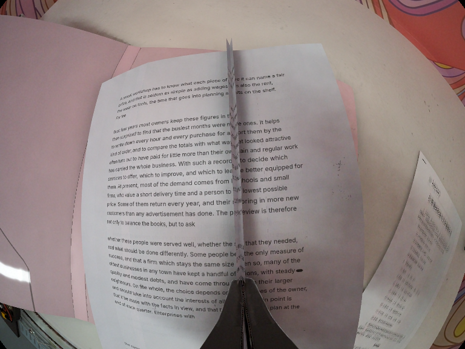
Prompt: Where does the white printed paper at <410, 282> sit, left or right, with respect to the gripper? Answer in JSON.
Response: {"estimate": "right"}

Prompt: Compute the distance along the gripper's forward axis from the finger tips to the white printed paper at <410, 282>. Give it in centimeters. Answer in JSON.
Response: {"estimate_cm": 2.7}

